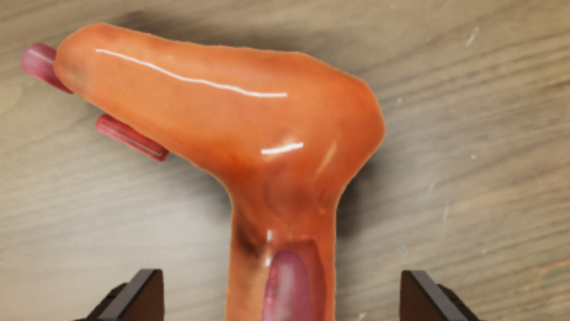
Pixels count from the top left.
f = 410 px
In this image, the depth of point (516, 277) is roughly twenty centimetres.
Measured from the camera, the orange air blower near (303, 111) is fourteen centimetres away.
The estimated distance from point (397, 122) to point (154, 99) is eleven centimetres.
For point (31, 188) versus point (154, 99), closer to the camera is point (154, 99).
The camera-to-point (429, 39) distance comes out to nineteen centimetres.
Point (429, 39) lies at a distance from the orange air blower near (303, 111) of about nine centimetres.
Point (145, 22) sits eighteen centimetres from the camera.
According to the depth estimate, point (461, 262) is twenty centimetres from the camera.
